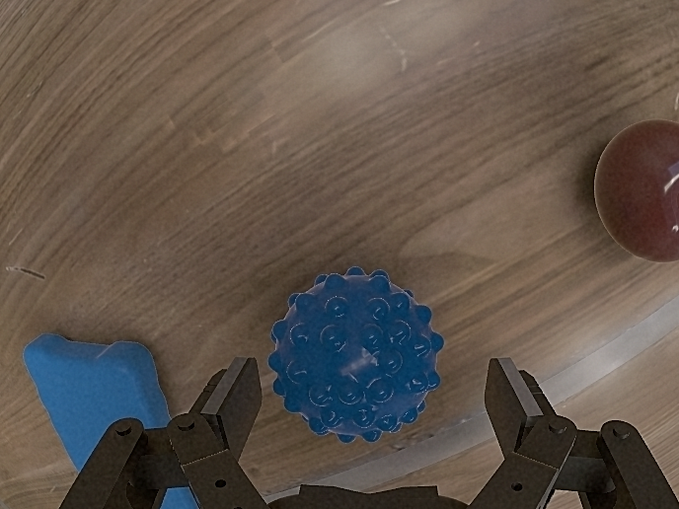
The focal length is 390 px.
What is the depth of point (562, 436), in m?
0.088
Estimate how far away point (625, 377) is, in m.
0.180
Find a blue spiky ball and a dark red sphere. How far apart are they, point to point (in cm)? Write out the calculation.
Blue spiky ball: at (325, 341), depth ≈ 10.9 cm
Dark red sphere: at (672, 205), depth ≈ 10.1 cm
Offset in the image plane ≈ 11.8 cm
Depth offset = 10.9 − 10.1 = 0.8 cm
Distance = √(offset in the image plane² + depth offset²) = √(11.8² + 0.8²) = 11.8 cm
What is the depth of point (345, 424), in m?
0.114
